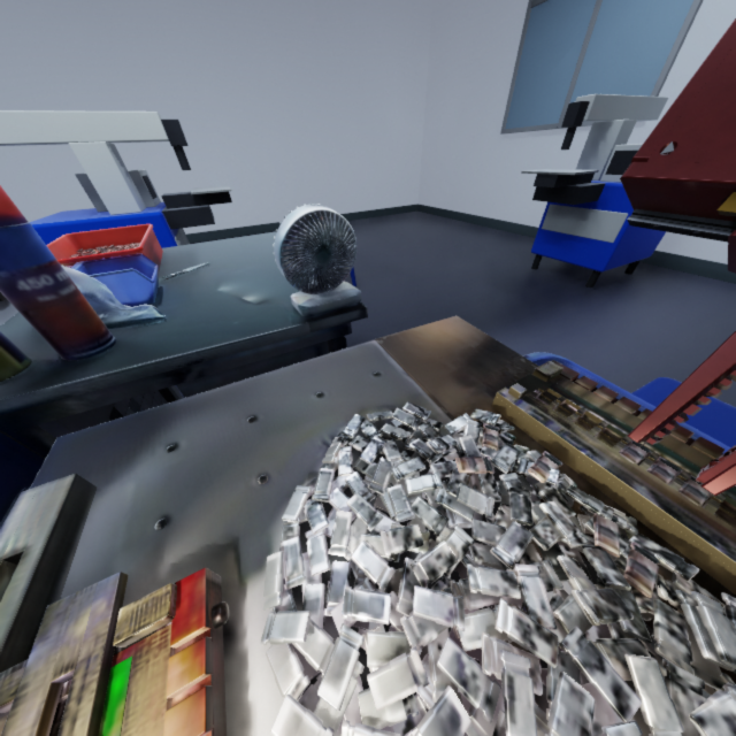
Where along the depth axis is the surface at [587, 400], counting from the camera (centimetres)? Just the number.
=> 16.3
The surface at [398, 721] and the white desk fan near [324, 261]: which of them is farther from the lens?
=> white desk fan near [324, 261]
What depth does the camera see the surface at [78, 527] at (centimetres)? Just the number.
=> 12.9
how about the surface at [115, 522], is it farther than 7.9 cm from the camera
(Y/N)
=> Y
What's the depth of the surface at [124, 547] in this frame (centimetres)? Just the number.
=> 12.4
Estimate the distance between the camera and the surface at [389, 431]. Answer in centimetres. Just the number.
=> 15.9
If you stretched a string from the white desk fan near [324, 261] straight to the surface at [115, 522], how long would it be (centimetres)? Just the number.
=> 38.6
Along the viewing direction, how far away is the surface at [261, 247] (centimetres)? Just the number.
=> 80.2
